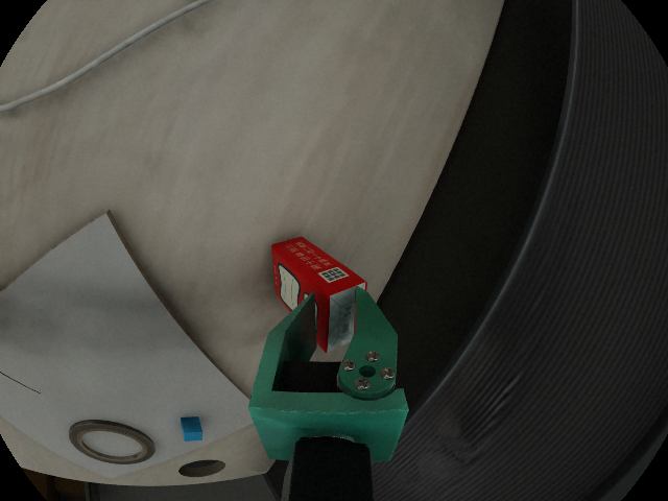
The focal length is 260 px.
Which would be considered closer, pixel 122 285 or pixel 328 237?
pixel 122 285

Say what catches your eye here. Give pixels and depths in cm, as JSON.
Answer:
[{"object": "blue cube", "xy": [192, 427], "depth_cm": 19.4}, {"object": "grey board", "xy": [61, 358], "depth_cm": 11.2}]

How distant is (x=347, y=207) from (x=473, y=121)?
0.594ft

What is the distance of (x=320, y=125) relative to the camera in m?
0.171

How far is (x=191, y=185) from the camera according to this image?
14.3 centimetres

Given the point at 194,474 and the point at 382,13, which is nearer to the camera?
the point at 382,13

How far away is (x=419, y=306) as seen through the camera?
25.2 cm

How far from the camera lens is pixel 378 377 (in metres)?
0.079

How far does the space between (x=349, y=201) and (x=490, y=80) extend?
0.765 feet

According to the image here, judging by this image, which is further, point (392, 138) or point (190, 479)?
point (190, 479)

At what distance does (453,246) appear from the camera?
0.237 m

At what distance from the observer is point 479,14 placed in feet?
0.628

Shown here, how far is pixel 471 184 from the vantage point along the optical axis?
233 millimetres

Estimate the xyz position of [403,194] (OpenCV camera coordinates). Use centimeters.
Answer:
(6.7, -5.4, 24.3)

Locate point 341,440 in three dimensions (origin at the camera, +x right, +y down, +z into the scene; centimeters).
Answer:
(0.3, 6.2, 7.0)

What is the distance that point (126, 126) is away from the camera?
4.14 inches

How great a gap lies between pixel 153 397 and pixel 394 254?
28.0 centimetres

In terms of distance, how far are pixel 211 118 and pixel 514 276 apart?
0.859 ft
